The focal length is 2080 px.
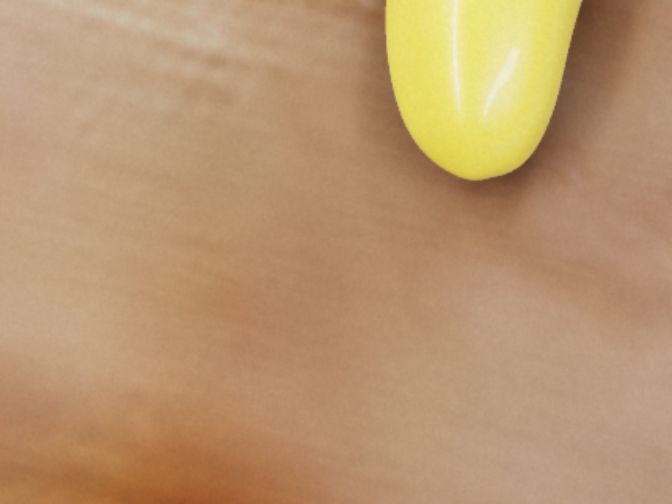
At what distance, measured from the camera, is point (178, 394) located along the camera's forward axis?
1.154ft

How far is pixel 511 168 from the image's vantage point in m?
0.35

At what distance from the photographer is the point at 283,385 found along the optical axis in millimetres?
351

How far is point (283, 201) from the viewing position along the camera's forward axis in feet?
1.19

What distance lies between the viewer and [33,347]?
35.6 centimetres

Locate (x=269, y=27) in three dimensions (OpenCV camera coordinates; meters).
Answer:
(-0.012, -0.040, 0.375)

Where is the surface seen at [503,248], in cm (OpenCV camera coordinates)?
(2.9, -0.1, 35.8)

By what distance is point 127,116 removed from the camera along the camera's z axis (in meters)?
0.37

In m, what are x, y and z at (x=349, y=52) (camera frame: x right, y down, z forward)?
(0.002, -0.035, 0.373)

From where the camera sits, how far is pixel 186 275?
359 mm

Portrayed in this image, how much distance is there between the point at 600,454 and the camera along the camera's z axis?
34.3cm

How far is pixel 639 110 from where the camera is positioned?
0.36m
